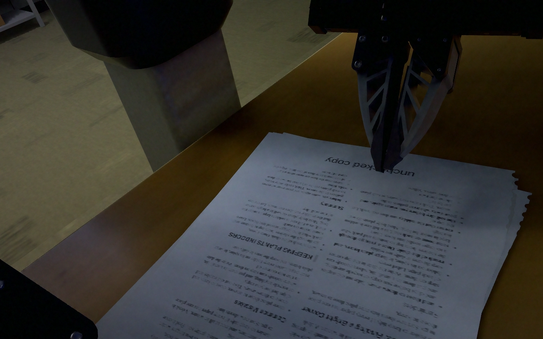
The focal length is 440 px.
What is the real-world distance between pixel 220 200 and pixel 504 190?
0.206 metres

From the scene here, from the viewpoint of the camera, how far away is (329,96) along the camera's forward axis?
44.6 cm

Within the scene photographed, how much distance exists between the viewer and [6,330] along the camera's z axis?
82 millimetres

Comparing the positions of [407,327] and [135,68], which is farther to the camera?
[135,68]

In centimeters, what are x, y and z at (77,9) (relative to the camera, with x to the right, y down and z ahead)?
(-16.2, -13.4, 37.1)

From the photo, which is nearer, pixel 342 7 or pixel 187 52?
pixel 342 7

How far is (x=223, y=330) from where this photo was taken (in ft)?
0.855

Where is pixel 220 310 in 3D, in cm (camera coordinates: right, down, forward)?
(-3.1, 8.7, 27.1)

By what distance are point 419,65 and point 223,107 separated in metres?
0.262

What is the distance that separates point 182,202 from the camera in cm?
36.1

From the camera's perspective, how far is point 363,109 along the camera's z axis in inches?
11.32

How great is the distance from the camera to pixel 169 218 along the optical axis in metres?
0.349

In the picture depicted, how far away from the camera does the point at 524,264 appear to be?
261mm

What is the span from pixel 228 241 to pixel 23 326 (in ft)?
0.765

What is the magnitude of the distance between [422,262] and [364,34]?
149 mm

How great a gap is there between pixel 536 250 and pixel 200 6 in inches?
13.05

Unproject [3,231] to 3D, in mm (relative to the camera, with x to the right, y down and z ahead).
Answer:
(-1004, 231, 1663)

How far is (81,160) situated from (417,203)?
188.5cm

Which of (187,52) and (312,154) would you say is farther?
(187,52)

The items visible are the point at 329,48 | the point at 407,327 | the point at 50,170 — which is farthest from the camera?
the point at 50,170

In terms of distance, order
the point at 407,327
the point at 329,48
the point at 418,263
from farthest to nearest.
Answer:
the point at 329,48, the point at 418,263, the point at 407,327

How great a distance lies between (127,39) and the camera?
0.375 meters

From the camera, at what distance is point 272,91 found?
1.561 feet
